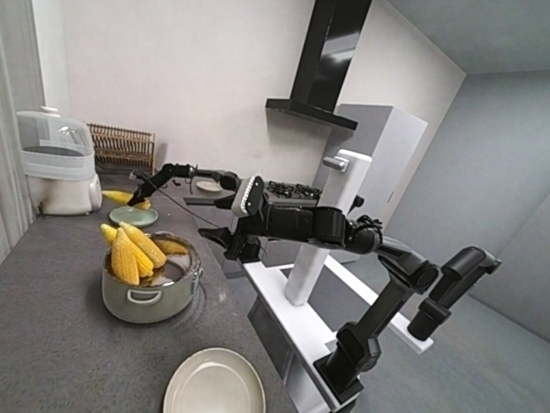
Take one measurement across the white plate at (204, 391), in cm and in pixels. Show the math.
Physical size ≈ 19.8 cm
Opposite edges: (163, 404), (264, 404)
Size in the image = 264 − 163 = 101 px
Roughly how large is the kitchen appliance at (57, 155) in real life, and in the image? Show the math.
Physical size ≈ 41.9 cm
Opposite edges: (49, 107), (68, 214)
Size in the image = √((68 − 49)² + (214 − 107)²) = 109 px
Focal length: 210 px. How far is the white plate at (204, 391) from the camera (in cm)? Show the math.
Depth = focal length × physical size / size in the image = 210 × 19.8 / 101 = 41.2 cm
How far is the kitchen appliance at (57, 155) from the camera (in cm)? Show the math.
Depth = focal length × physical size / size in the image = 210 × 41.9 / 109 = 80.7 cm
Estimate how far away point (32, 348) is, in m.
0.45
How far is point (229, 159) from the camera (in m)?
2.06
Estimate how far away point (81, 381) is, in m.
0.42
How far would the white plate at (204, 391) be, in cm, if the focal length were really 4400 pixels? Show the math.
Depth = focal length × physical size / size in the image = 4400 × 19.8 / 101 = 862.6 cm
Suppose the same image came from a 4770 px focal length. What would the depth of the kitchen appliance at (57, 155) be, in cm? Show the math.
Depth = focal length × physical size / size in the image = 4770 × 41.9 / 109 = 1833.6 cm
